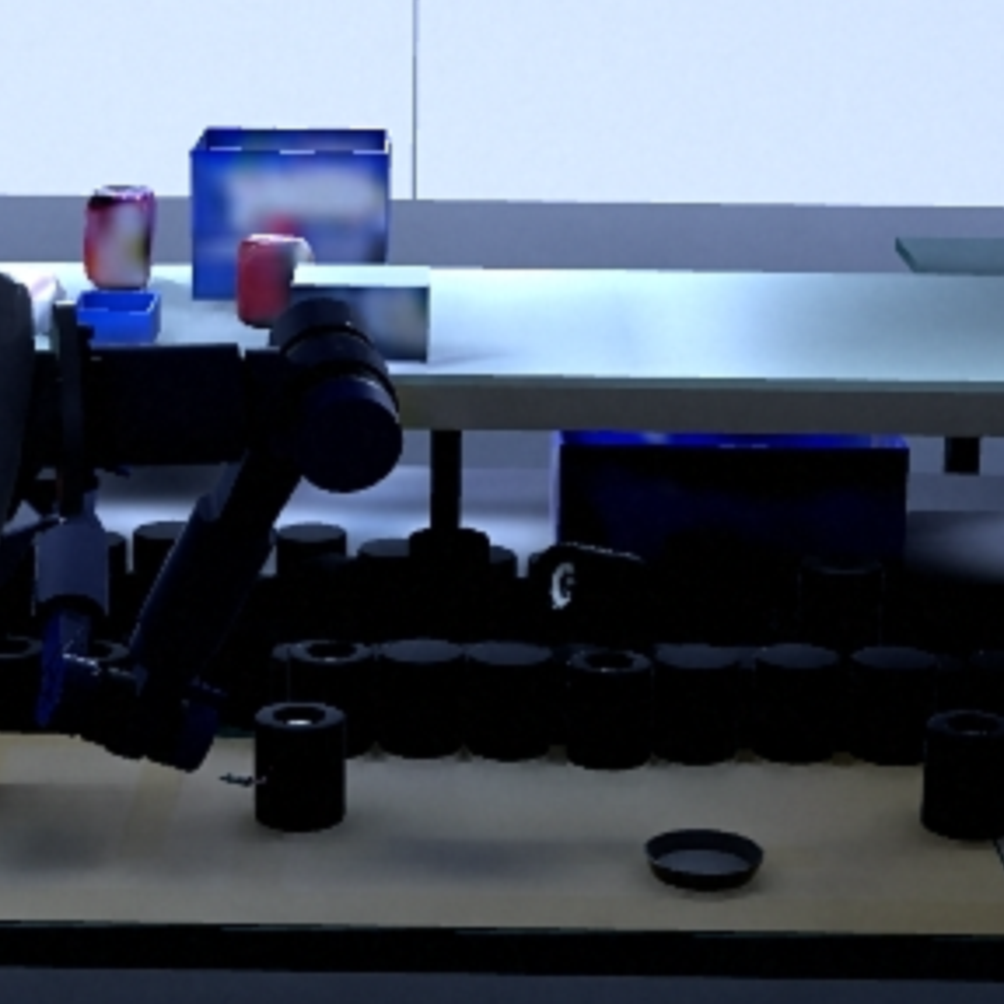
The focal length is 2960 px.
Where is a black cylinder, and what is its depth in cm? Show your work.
Location: (680, 732)
Edge pixels: (692, 765), (698, 644)
Span in pixels = sqrt((698 - 692)**2 + (765 - 644)**2) = 121 px
Real span ~ 12.7 cm
Depth = focal length * real span / span in pixels = 2960 * 12.7 / 121 = 310.7 cm
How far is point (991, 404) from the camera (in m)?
3.00
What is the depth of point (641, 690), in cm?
300.0
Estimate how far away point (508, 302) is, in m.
3.35
